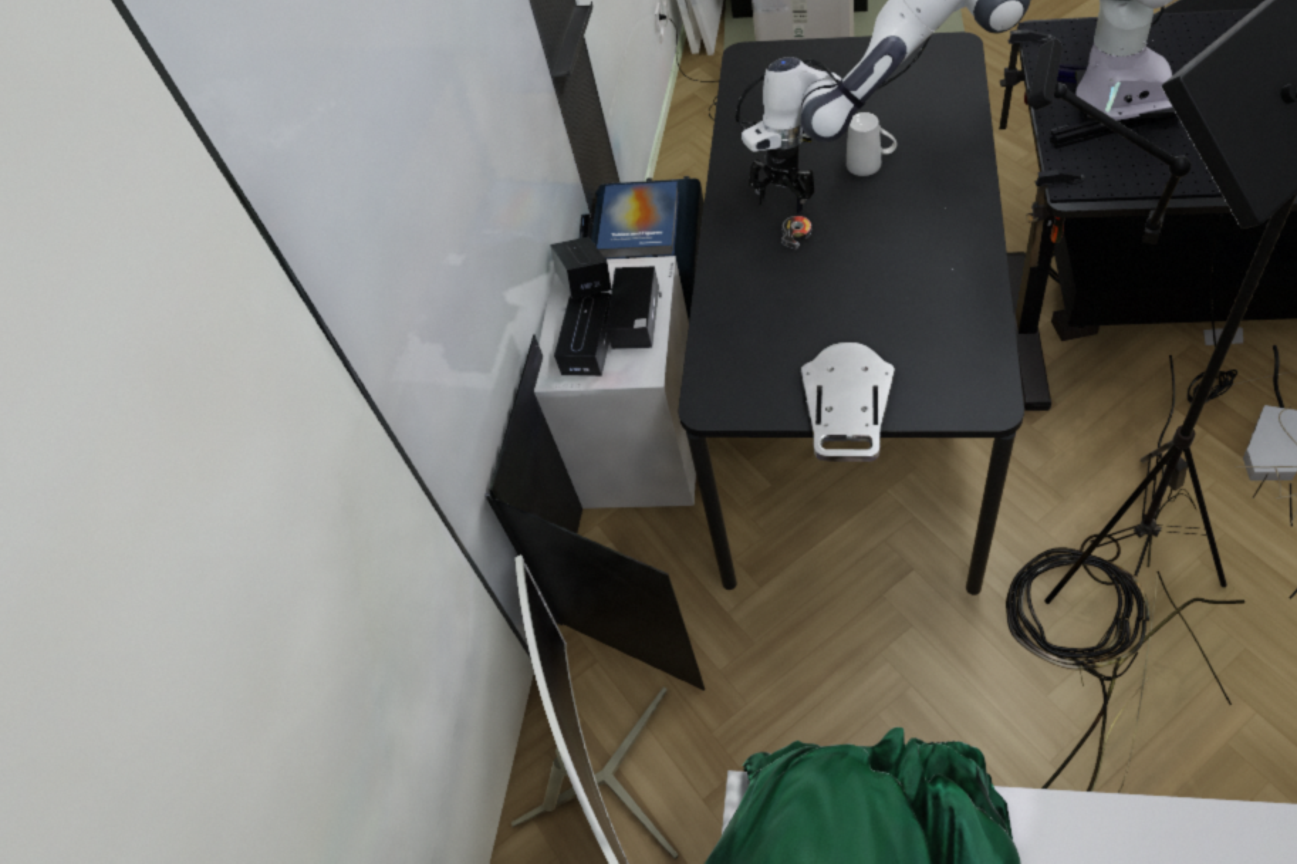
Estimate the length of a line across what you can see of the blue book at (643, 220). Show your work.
Actual span ≈ 20.9 cm
Opposite edges: (601, 220), (677, 220)
Apparent span = 677 − 601 = 76 px
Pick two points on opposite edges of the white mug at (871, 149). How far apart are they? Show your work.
Actual span ≈ 14.3 cm
Opposite edges: (871, 113), (871, 174)
Apparent span = 174 − 113 = 61 px
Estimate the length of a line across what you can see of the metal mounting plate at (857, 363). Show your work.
Actual span ≈ 16.2 cm
Opposite edges: (806, 402), (887, 402)
Apparent span = 887 − 806 = 81 px
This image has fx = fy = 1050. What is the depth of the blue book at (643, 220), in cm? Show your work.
Depth = focal length × actual span / apparent span = 1050 × 20.9 / 76 = 288.8 cm
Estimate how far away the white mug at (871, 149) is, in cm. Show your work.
Depth = focal length × actual span / apparent span = 1050 × 14.3 / 61 = 246.1 cm
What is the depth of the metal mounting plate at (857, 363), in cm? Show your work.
Depth = focal length × actual span / apparent span = 1050 × 16.2 / 81 = 210.0 cm
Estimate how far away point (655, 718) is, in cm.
255.5
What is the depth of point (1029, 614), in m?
2.612
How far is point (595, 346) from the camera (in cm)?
245.9
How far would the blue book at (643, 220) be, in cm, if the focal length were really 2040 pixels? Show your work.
Depth = focal length × actual span / apparent span = 2040 × 20.9 / 76 = 561.0 cm
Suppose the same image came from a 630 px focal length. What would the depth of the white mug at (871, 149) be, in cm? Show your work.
Depth = focal length × actual span / apparent span = 630 × 14.3 / 61 = 147.7 cm
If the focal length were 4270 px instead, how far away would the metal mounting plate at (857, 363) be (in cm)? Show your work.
Depth = focal length × actual span / apparent span = 4270 × 16.2 / 81 = 854.0 cm
